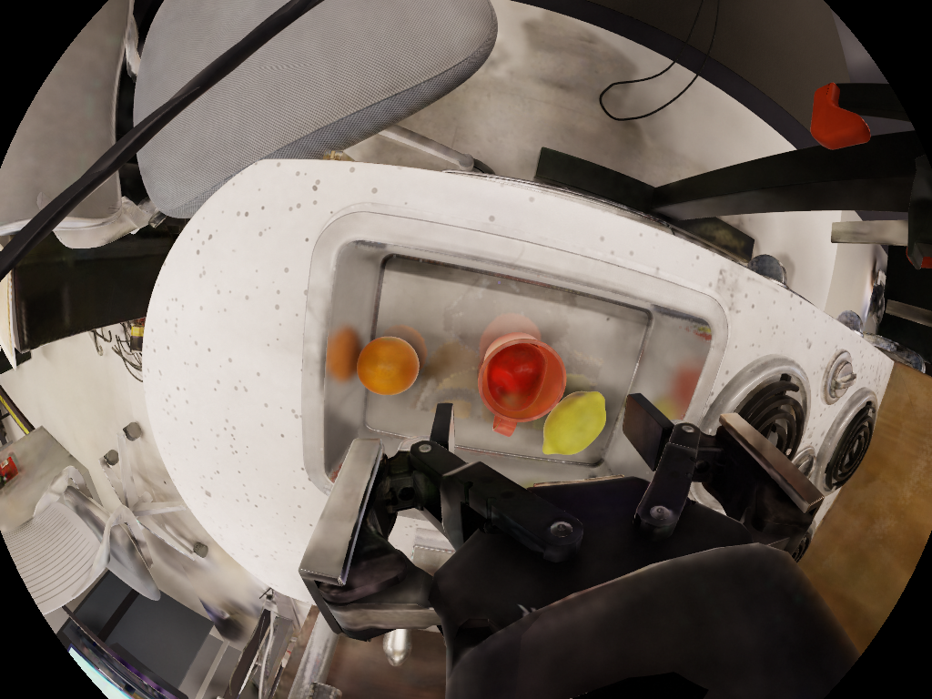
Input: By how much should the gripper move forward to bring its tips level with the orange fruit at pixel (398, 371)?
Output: The orange fruit at pixel (398, 371): 5.2 cm.
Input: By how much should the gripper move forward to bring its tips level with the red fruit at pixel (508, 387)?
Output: The red fruit at pixel (508, 387): 4.0 cm.
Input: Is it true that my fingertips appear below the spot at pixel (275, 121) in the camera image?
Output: Yes.
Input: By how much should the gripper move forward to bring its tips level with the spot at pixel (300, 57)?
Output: The spot at pixel (300, 57): 12.8 cm.
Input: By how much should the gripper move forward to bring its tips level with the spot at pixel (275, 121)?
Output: The spot at pixel (275, 121): 12.6 cm.
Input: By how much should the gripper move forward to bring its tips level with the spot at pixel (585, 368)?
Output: The spot at pixel (585, 368): 8.6 cm.
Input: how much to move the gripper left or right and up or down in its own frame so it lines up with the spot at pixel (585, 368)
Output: The gripper should go 5.4 cm to the right and 1.4 cm down.
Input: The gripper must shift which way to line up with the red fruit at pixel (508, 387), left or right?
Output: The red fruit at pixel (508, 387)? left.
